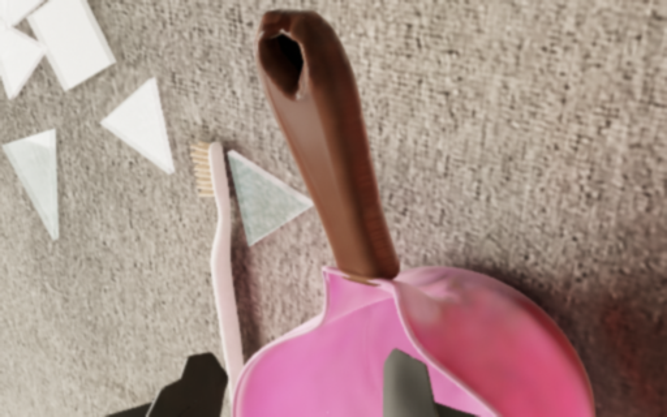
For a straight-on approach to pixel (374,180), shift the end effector 3cm right and 0cm up.
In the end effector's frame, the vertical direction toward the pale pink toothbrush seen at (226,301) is down.
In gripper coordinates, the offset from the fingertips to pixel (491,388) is 7cm right, 8cm down and 15cm forward.
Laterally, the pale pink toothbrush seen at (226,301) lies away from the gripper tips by 4cm left.
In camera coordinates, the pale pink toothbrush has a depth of 48cm.
